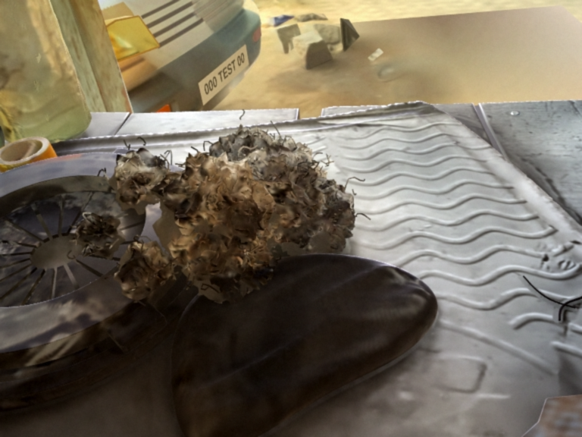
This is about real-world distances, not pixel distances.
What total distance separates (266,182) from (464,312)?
0.442 feet

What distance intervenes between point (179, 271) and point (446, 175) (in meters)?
0.22

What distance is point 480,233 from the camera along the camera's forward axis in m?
0.34

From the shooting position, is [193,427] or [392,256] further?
[392,256]

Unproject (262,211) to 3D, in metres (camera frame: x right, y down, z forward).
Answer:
(-0.016, -0.004, 0.280)

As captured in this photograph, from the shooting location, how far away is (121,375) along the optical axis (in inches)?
10.83

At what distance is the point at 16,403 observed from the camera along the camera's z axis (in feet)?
0.86

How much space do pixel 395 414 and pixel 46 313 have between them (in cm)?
19.7

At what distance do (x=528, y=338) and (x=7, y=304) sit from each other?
1.005ft

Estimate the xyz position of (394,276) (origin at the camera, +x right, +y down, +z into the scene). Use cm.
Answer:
(6.0, 3.4, 29.2)

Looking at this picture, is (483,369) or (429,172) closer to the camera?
(483,369)

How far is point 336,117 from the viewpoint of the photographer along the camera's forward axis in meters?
0.48

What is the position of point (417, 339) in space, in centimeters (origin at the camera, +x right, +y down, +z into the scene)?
(6.7, 6.4, 26.6)

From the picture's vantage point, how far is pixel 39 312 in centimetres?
28.4

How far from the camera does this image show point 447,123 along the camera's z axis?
0.45m

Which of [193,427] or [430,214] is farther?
[430,214]

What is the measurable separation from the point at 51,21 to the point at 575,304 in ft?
1.59

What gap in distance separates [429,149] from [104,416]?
12.41 inches

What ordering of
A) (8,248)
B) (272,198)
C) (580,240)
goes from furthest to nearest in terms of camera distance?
1. (8,248)
2. (580,240)
3. (272,198)

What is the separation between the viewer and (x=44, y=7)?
17.99 inches

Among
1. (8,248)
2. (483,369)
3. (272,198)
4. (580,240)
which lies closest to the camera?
(483,369)

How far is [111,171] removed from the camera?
1.279 ft

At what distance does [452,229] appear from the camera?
341 mm
